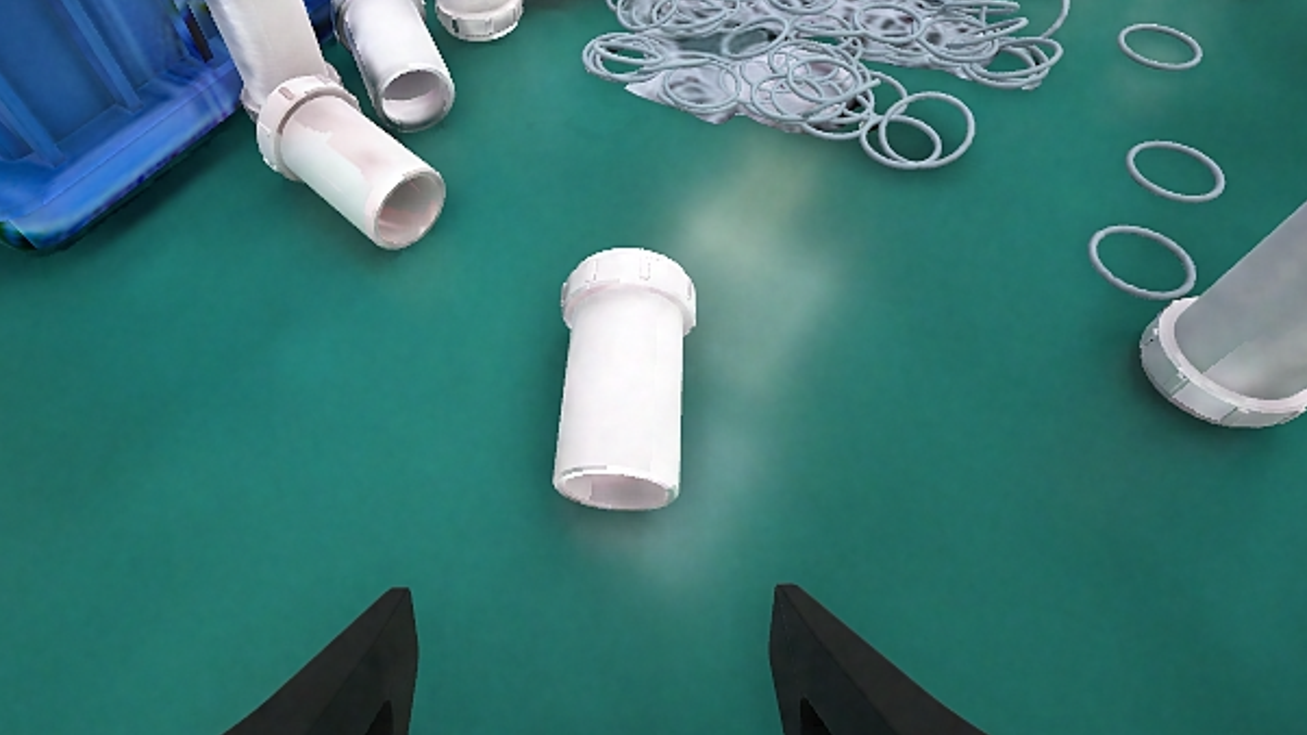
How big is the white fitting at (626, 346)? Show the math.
Actual size ≈ 5.5 cm
Edges: (619, 510), (631, 248)
Size in pixels = sqrt((631 - 619)^2 + (510 - 248)^2) = 262 px
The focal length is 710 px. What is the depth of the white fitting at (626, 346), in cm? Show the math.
Distance = focal length * actual size / size in pixels = 710 * 5.5 / 262 = 14.9 cm
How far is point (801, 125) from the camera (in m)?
0.21
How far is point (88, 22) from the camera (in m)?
0.19
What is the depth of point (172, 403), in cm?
16.9
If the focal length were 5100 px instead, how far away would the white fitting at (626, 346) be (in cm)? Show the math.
Distance = focal length * actual size / size in pixels = 5100 * 5.5 / 262 = 107.1 cm
